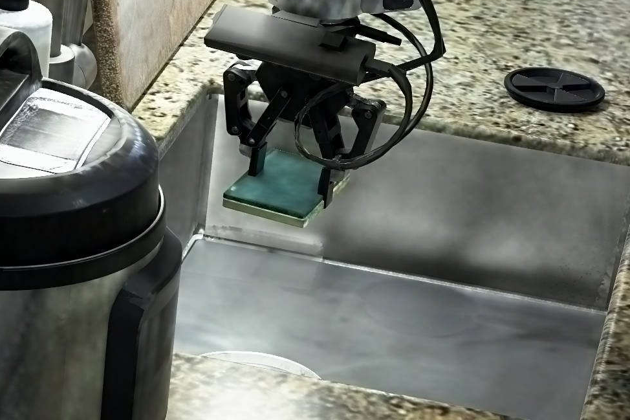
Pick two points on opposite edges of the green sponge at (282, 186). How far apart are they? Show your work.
Real size ~ 7.4 cm
Edges: (241, 176), (322, 197)
Size in the image = sqrt((322 - 241)**2 + (197 - 176)**2) = 84 px
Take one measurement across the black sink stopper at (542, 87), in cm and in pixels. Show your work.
Real size ~ 9.0 cm
Edges: (504, 81), (604, 98)
Size in the image = sqrt((604 - 504)**2 + (98 - 81)**2) = 101 px
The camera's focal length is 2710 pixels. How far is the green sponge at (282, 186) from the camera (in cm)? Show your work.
Depth = focal length * real size / size in the image = 2710 * 7.4 / 84 = 238.7 cm
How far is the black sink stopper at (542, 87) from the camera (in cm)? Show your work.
Depth = focal length * real size / size in the image = 2710 * 9.0 / 101 = 241.5 cm
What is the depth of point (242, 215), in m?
2.42
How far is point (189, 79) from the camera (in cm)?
238.3
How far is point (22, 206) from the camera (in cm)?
153.9
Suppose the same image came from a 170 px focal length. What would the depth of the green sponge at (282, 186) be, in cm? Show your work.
Depth = focal length * real size / size in the image = 170 * 7.4 / 84 = 15.0 cm
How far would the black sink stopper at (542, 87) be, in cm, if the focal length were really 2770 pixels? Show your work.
Depth = focal length * real size / size in the image = 2770 * 9.0 / 101 = 246.8 cm
